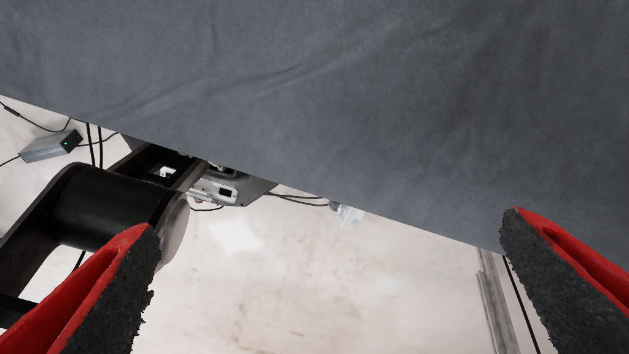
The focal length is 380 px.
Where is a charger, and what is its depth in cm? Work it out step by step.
Location: (39, 153)
Edge pixels: (18, 155), (82, 138)
Span in pixels = sqrt((82 - 18)^2 + (155 - 138)^2) = 66 px
Actual span ≈ 24.5 cm
Depth = focal length * actual span / span in pixels = 380 * 24.5 / 66 = 141.1 cm
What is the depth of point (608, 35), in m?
0.188
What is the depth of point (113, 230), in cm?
53.2
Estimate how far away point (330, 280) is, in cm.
187.7
